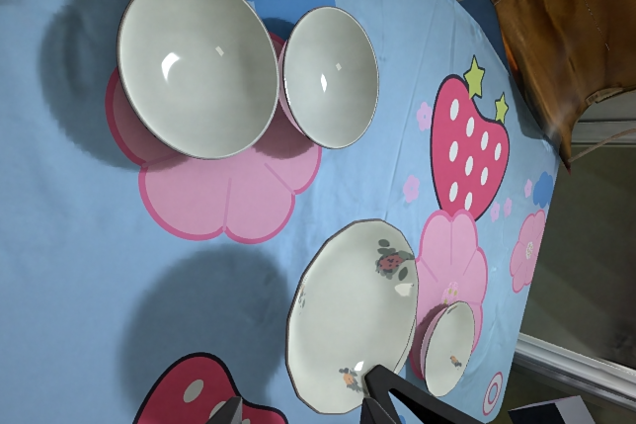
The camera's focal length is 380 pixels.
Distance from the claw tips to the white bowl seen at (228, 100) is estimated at 18 cm.
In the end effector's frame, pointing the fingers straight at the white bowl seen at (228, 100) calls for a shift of 5 cm left and 9 cm up.
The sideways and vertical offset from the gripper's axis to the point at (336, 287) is 2 cm right and 2 cm down.
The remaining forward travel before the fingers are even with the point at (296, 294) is 8 cm.
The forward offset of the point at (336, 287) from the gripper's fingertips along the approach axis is 12 cm.
